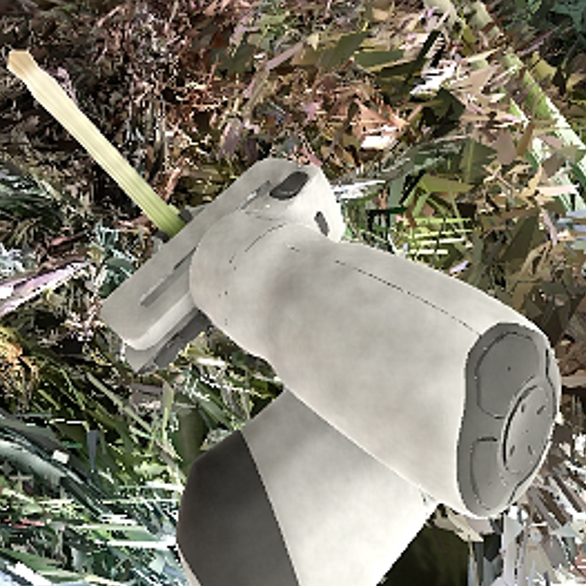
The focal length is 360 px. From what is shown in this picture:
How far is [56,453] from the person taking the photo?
1.596ft

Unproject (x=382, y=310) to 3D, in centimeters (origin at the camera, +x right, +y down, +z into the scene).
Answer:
(2.9, 0.2, 15.4)

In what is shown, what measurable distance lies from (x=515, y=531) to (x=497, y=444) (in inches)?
18.53

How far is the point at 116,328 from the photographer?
246mm

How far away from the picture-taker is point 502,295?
48.6 cm

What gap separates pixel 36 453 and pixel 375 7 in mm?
778

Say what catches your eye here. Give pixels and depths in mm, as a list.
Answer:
- long leaf stalk [157, 208]: 320 mm

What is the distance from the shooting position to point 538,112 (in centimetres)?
54.5

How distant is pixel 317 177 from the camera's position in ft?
0.822

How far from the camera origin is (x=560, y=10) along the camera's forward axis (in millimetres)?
610

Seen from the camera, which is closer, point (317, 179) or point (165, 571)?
point (317, 179)

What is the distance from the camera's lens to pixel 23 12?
2.512 feet

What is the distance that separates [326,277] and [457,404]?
2.59 inches

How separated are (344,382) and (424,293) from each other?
0.046 metres

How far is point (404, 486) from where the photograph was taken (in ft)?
0.700

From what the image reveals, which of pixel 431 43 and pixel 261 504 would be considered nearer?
pixel 261 504

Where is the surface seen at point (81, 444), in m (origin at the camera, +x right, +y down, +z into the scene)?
(-0.307, 0.198, 0.499)

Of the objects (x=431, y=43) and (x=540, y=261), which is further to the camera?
(x=540, y=261)
